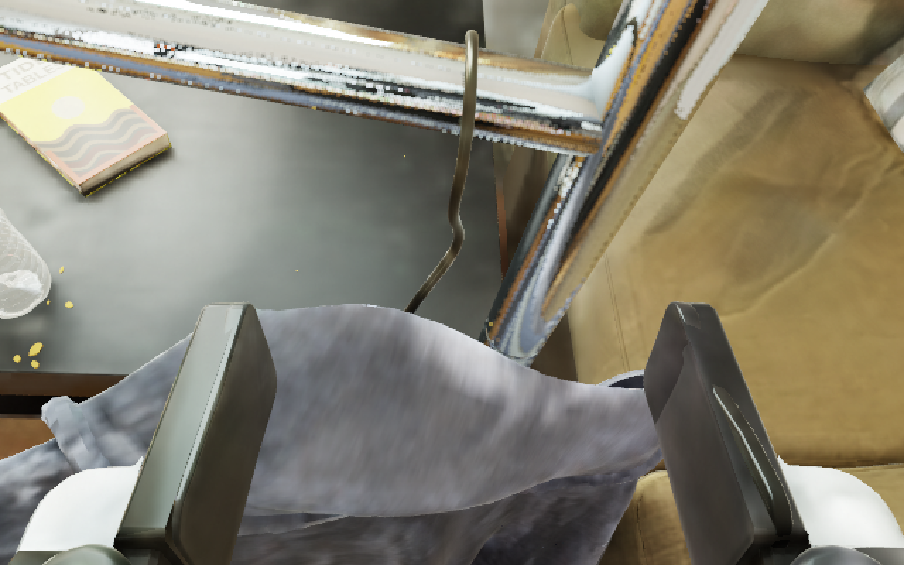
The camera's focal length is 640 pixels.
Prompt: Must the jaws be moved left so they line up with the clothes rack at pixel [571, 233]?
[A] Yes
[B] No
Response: [B]

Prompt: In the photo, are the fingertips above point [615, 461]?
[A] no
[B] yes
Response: [B]

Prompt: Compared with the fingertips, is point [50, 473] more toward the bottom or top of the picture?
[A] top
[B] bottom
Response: [B]

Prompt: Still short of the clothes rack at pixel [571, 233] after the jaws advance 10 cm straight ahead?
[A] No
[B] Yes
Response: [A]

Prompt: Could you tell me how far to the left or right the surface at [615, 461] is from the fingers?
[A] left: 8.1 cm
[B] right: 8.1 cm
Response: [B]

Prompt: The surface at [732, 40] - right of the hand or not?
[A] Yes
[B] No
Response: [A]

